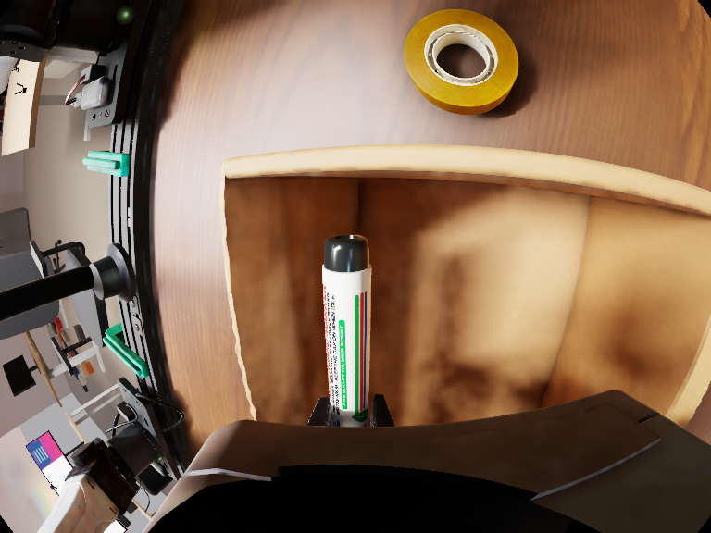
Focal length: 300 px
How far do you have to raise or lower the gripper, in its own frame, to point straight at the yellow tape roll at column 421, row 41?
up by 144 mm
remaining gripper advance to the yellow tape roll at column 421, row 41?
80 mm
Which way must you shift to be aligned with the yellow tape roll at column 421, row 41: left or right?
right
